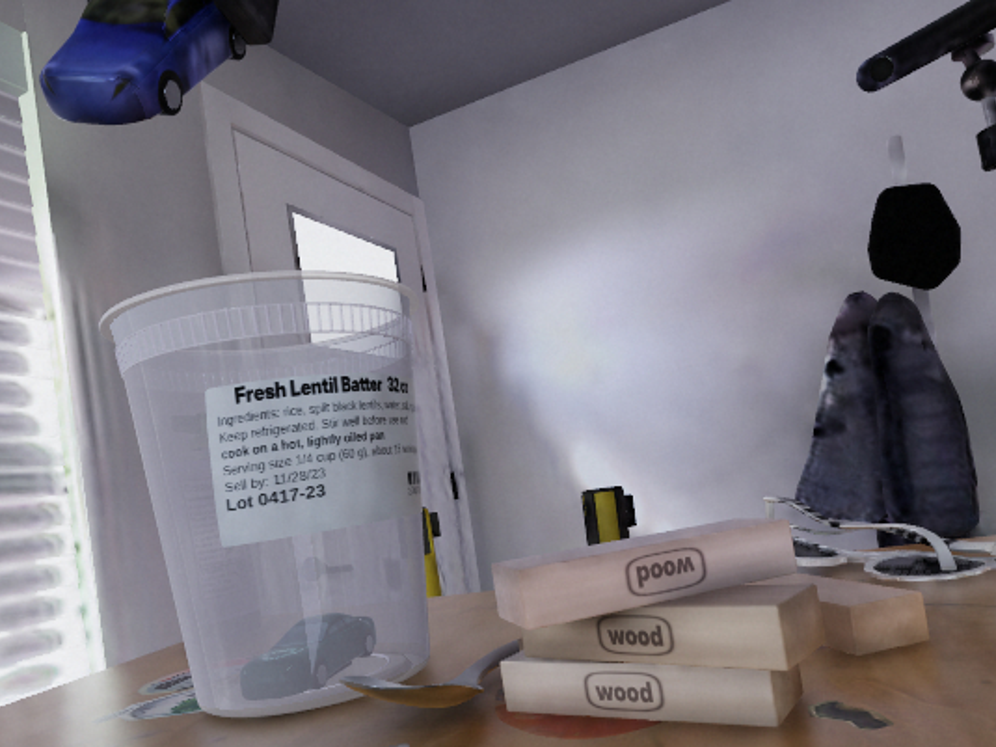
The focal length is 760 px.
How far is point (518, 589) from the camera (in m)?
0.179
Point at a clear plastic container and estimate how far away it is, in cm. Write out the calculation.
Position in the image: (296, 505)
Edge pixels: (156, 518), (418, 453)
Apparent size = √((418 − 156)² + (518 − 453)²) = 270 px
True size ≈ 9.1 cm
Depth = focal length × true size / apparent size = 760 × 9.1 / 270 = 25.6 cm
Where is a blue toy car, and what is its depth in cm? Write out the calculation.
Position in the image: (177, 49)
Edge pixels: (46, 62), (223, 62)
Apparent size = 223 − 46 = 177 px
True size ≈ 4.5 cm
Depth = focal length × true size / apparent size = 760 × 4.5 / 177 = 19.3 cm
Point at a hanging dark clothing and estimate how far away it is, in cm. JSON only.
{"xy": [915, 418], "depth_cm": 183.2}
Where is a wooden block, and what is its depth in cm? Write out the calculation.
Position in the image: (672, 626)
Edge pixels: (521, 635), (822, 625)
Apparent size = √((822 − 521)² + (635 − 625)²) = 301 px
True size ≈ 7.8 cm
Depth = focal length × true size / apparent size = 760 × 7.8 / 301 = 19.7 cm
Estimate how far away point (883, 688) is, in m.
0.187
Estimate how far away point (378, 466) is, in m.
0.259
